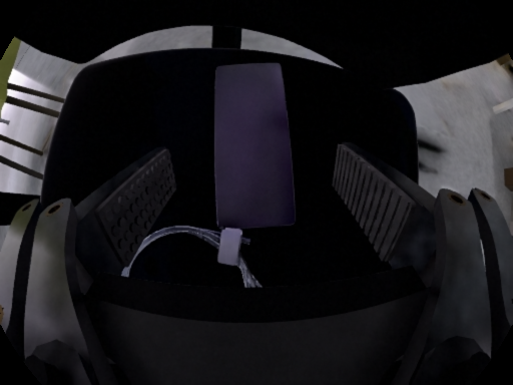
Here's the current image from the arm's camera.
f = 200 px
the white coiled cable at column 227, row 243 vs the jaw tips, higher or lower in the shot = lower
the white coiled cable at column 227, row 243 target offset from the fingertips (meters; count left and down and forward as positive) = 0.020, 0.071, 0.012
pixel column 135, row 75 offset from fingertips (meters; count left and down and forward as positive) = 0.137, -0.068, 0.120
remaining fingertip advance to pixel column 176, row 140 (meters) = 0.073
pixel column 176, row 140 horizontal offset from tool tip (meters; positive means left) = 0.071
